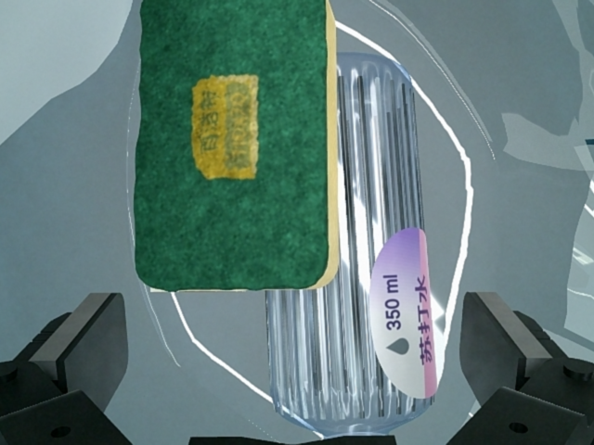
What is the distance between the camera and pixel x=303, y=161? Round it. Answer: 19 cm
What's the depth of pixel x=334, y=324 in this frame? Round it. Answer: 21 cm
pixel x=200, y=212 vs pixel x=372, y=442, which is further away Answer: pixel x=200, y=212
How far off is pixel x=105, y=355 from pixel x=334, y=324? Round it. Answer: 10 cm
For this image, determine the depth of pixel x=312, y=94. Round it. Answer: 19 cm
